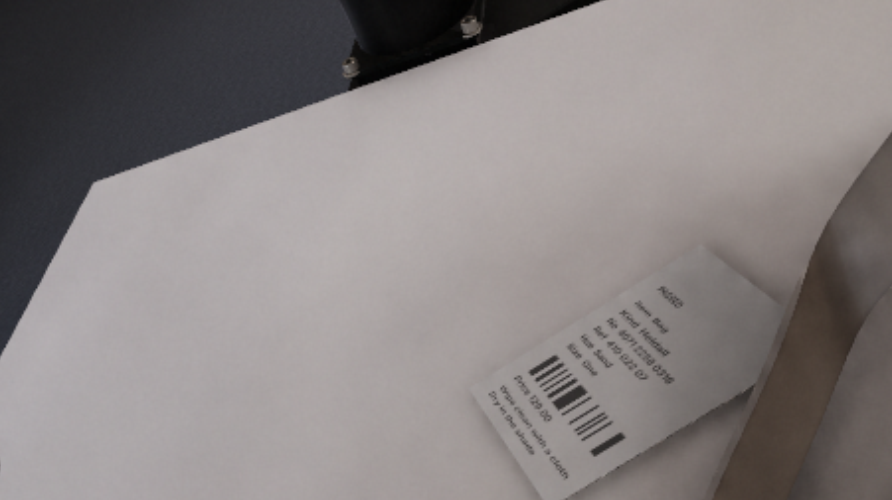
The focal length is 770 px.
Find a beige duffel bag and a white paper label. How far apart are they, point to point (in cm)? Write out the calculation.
Beige duffel bag: pixel (869, 244), depth ≈ 18.2 cm
White paper label: pixel (687, 342), depth ≈ 23.4 cm
Offset in the image plane ≈ 3.1 cm
Depth offset = 23.4 − 18.2 = 5.2 cm
Straight-line distance = √(offset in the image plane² + depth offset²) = √(3.1² + 5.2²) = 6.1 cm
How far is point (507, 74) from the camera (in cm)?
37.6
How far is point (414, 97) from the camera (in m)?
0.402
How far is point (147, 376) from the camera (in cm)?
35.4
